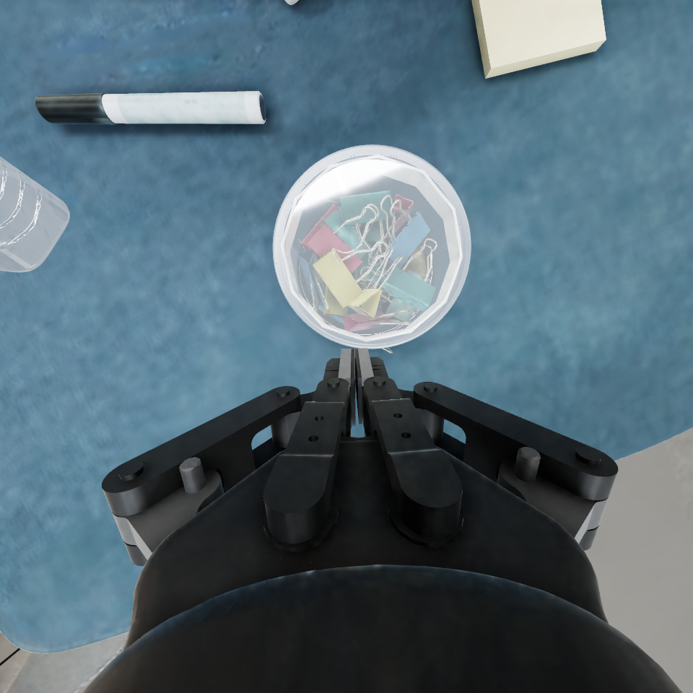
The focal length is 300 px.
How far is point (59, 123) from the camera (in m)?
0.211
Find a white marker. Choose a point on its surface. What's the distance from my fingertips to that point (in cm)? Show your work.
Where the fingertips would meet: pixel (355, 371), depth ≈ 15.4 cm
White marker: pixel (237, 107), depth ≈ 19.4 cm
Forward = object depth − fingertip depth = 19.4 − 15.4 = 4.0 cm
Right of the fingertips ≈ -7.5 cm
Down from the fingertips ≈ -16.5 cm
Straight-line distance = √(forward² + right² + down²) = √(4.0² + (-7.5)² + (-16.5)²) = 18.6 cm
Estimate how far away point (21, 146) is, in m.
0.212
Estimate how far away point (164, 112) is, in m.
0.196
